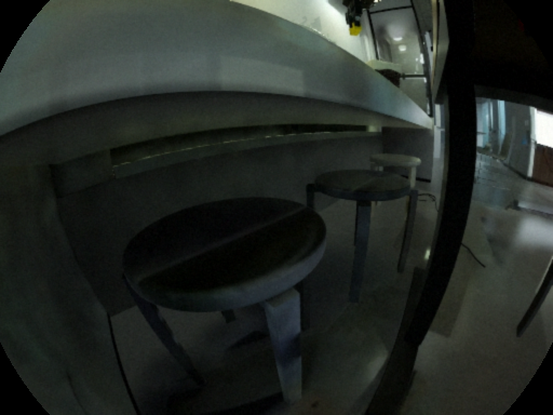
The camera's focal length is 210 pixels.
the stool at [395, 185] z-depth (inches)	24.3
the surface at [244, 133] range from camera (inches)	45.2
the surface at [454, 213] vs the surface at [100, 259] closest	surface at [454, 213]
